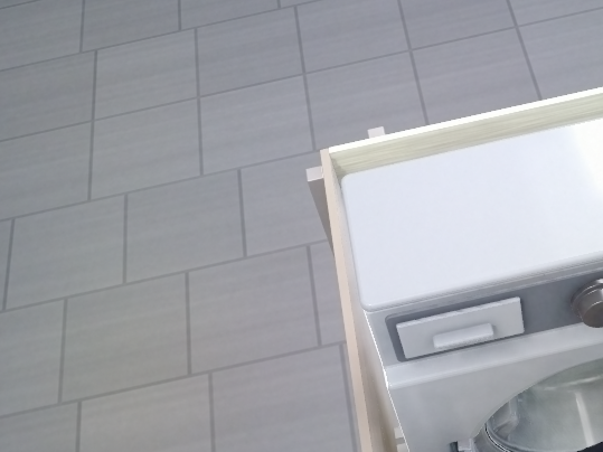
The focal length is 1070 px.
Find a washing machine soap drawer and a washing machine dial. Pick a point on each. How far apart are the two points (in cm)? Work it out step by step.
Washing machine soap drawer: at (483, 322), depth ≈ 86.3 cm
Washing machine dial: at (590, 300), depth ≈ 84.8 cm
Gap across the image ≈ 8.6 cm
Depth gap = 86.3 − 84.8 = 1.5 cm
Distance = √(gap across the image² + depth gap²) = √(8.6² + 1.5²) = 8.7 cm
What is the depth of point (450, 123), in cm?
120.7
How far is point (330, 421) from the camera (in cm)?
231.4
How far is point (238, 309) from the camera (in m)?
2.533
